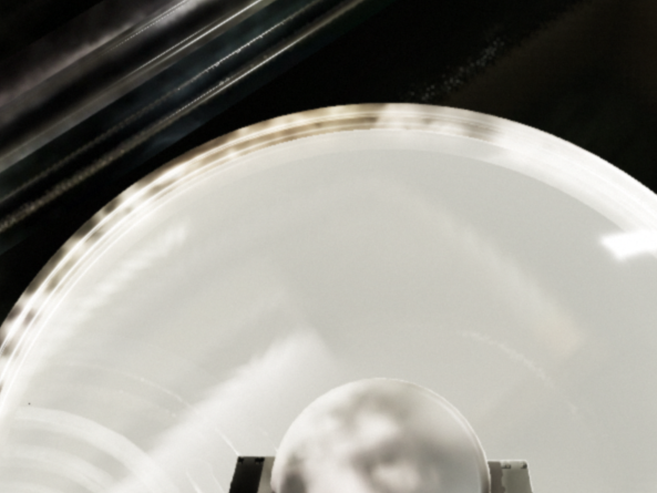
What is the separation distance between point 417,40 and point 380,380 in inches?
8.71

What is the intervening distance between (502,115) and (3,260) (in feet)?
0.62

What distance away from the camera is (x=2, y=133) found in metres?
0.34

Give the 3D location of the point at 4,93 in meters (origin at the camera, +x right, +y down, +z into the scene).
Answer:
(-0.113, -0.054, 0.341)

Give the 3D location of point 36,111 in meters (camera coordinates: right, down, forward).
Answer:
(-0.103, -0.048, 0.344)

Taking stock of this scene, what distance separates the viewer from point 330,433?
16.2 cm

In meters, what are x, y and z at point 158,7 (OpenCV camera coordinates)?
(-0.061, -0.086, 0.347)

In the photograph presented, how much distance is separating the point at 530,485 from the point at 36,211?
0.798ft

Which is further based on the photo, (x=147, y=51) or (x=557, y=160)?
(x=147, y=51)

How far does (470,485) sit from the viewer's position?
157 millimetres

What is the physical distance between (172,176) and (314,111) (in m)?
0.04

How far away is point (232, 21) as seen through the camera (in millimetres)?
359

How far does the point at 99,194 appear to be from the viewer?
35.1 cm

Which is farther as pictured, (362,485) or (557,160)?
(557,160)

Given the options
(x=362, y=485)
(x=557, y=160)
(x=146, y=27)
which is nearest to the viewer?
(x=362, y=485)

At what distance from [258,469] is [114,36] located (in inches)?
8.69

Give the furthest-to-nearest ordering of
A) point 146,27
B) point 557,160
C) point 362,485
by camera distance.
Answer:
point 146,27, point 557,160, point 362,485

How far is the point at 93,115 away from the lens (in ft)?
1.15

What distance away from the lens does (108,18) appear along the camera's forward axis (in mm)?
347

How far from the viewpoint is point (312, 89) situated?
357 mm

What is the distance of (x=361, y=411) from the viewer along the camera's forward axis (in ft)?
0.53

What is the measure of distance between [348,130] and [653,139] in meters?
0.16

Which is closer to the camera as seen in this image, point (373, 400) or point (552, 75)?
point (373, 400)
